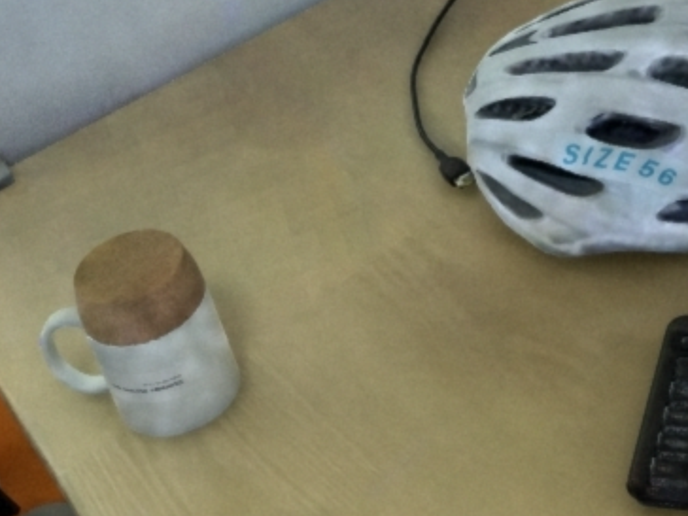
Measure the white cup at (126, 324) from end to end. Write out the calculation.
Real span: about 13.6 cm
Edges: (96, 246), (169, 436)
Span in the image = sqrt((169 - 96)^2 + (436 - 246)^2) = 204 px
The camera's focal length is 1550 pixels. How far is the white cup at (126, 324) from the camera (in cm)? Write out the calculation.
Distance from the camera = focal length * real span / span in the image = 1550 * 13.6 / 204 = 103.3 cm
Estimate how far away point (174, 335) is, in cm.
99.5
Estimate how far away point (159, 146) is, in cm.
131.4
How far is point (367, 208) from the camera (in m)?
1.164
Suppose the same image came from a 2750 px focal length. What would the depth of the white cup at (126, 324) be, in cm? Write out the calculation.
Distance from the camera = focal length * real span / span in the image = 2750 * 13.6 / 204 = 183.3 cm
